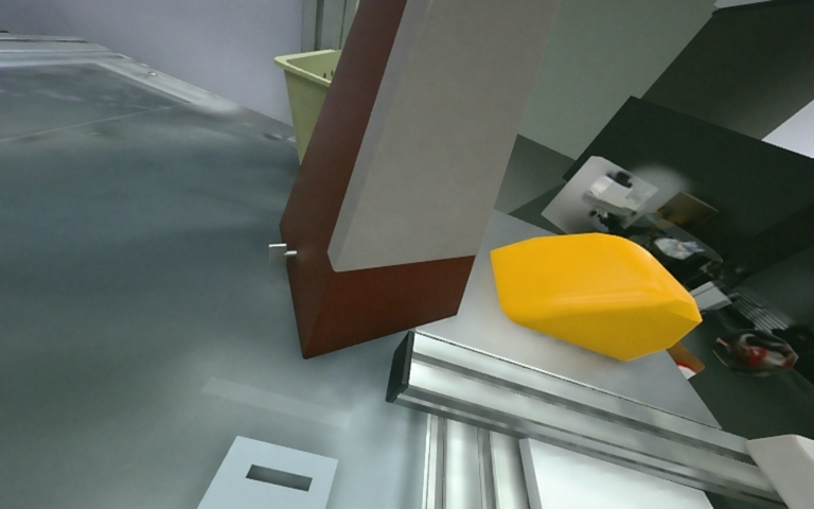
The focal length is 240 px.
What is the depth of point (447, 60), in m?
0.079
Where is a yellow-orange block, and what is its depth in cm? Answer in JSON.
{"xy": [646, 304], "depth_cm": 18.3}
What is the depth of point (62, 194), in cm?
15.5
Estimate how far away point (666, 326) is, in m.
0.192
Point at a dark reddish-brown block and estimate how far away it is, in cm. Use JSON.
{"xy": [375, 191], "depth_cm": 9.4}
